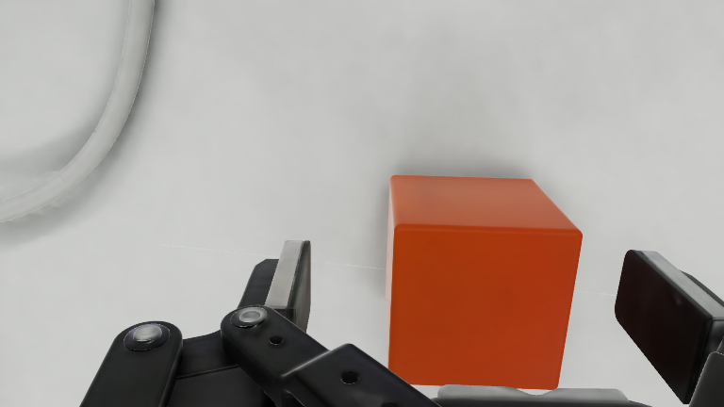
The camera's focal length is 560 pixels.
Relative to the end effector, the surface at <655, 19> falls on the right.
Getting the TCP in line with the surface at <30, 22> takes 0.135 m to the left and 0.065 m up.
In the gripper's frame, the surface at <655, 19> sits relative to its pointing line, up or down, at 0.066 m up.
Distance from the claw tips to the surface at <9, 18> is estimated at 0.161 m.
